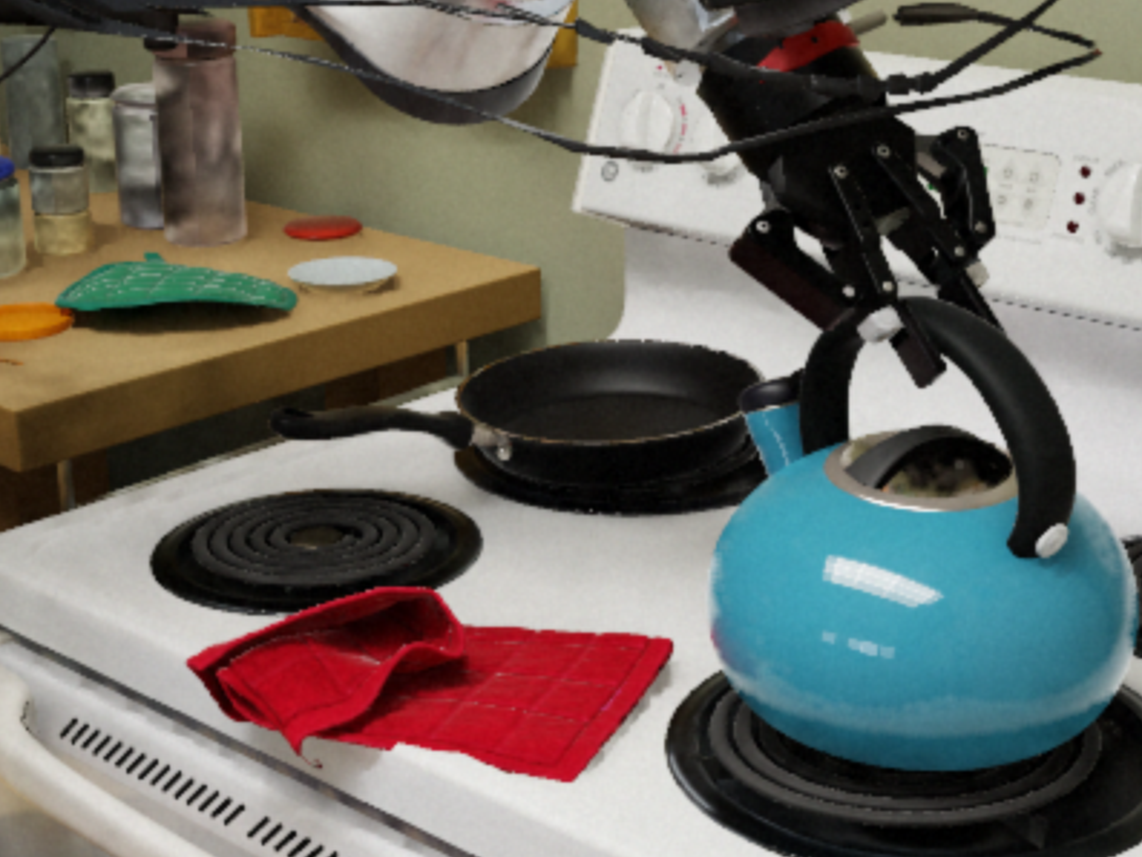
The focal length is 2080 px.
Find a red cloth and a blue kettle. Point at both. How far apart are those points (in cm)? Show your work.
Red cloth: pixel (372, 680), depth ≈ 100.9 cm
Blue kettle: pixel (950, 590), depth ≈ 89.5 cm
Gap in the image plane ≈ 27.3 cm
Depth gap = 100.9 − 89.5 = 11.4 cm
Straight-line distance = √(gap in the image plane² + depth gap²) = √(27.3² + 11.4²) = 29.6 cm
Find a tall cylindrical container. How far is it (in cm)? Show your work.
Position in the image: (211, 93)
Opposite edges: (192, 17), (205, 246)
Apparent size = √((205 − 192)² + (246 − 17)²) = 229 px
True size ≈ 21.2 cm
Distance from the camera = focal length × true size / apparent size = 2080 × 21.2 / 229 = 192.6 cm
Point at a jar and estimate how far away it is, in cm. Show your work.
Position in the image: (53, 176)
Opposite edges: (55, 144), (65, 255)
Apparent size = √((65 − 55)² + (255 − 144)²) = 111 px
True size ≈ 10.2 cm
Distance from the camera = focal length × true size / apparent size = 2080 × 10.2 / 111 = 191.1 cm
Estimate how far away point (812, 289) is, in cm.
91.5
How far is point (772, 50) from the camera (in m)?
0.933
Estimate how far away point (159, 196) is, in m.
1.992
